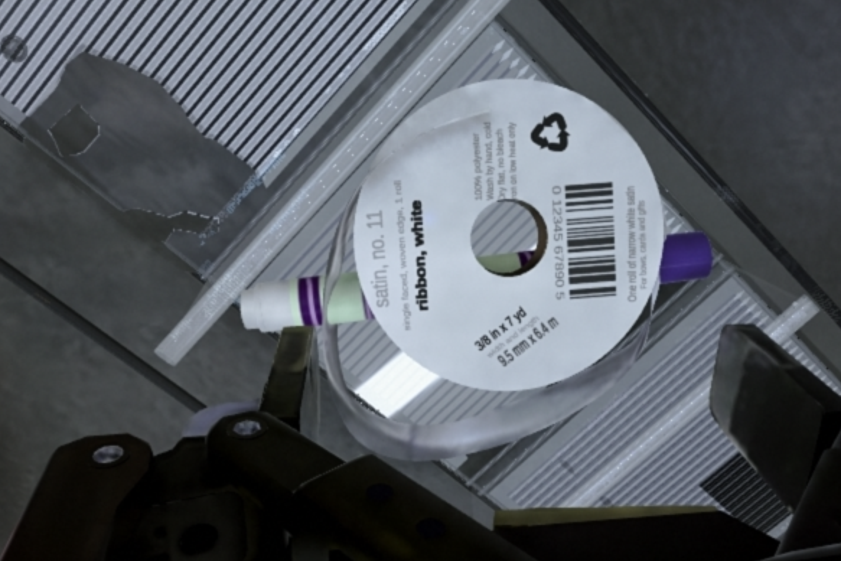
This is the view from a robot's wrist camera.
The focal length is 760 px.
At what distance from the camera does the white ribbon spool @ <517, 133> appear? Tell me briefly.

The estimated depth of the white ribbon spool @ <517, 133> from the camera is 197 mm.

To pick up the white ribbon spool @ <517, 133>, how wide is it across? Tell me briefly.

The width of the white ribbon spool @ <517, 133> is 90 mm.

